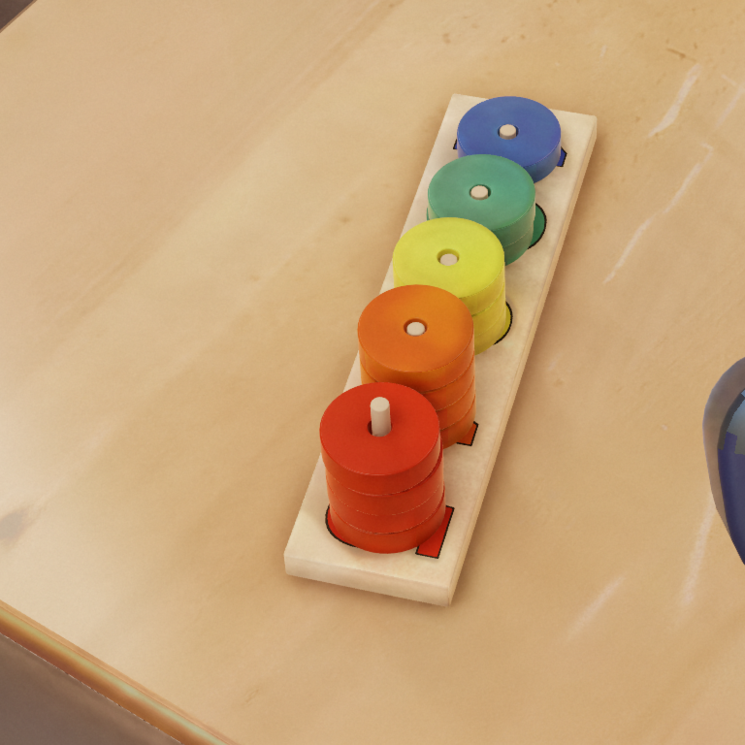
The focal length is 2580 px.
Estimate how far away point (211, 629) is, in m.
0.806
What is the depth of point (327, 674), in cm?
79.3
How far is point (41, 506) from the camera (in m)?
0.841
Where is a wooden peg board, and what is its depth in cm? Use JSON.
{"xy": [399, 578], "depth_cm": 80.1}
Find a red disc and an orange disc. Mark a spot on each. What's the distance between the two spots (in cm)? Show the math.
Red disc: pixel (351, 410), depth ≈ 79.1 cm
Orange disc: pixel (444, 353), depth ≈ 80.4 cm
Offset in the image plane ≈ 3.4 cm
Depth offset = 80.4 - 79.1 = 1.3 cm
Total distance = √(offset in the image plane² + depth offset²) = √(3.4² + 1.3²) = 3.6 cm
